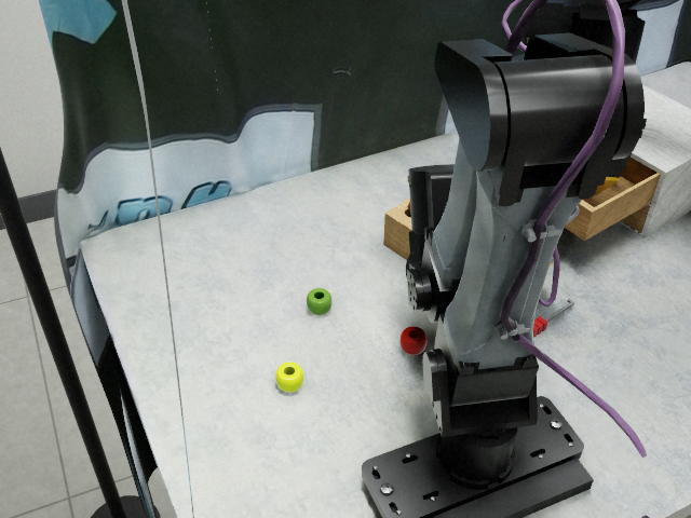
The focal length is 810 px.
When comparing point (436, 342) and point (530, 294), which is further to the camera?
point (436, 342)

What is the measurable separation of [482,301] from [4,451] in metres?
1.366

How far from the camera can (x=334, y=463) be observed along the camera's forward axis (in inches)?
29.60

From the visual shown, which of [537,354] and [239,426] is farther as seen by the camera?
[239,426]

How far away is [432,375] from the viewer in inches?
25.78

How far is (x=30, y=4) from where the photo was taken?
71.96 inches

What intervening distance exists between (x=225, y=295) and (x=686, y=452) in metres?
0.504

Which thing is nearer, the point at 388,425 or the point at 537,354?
the point at 537,354

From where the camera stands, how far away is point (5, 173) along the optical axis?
945 millimetres

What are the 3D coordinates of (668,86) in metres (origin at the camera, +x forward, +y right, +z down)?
(1.262, 0.506, -0.270)

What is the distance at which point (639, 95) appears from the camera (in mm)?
453

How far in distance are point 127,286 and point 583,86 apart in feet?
2.047

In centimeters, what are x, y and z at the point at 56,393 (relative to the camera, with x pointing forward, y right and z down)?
(174.2, -62.4, 29.0)

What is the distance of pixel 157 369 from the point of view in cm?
83.5

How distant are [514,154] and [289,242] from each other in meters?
0.552

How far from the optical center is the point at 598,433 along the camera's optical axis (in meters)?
0.778

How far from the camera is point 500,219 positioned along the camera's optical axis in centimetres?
50.9
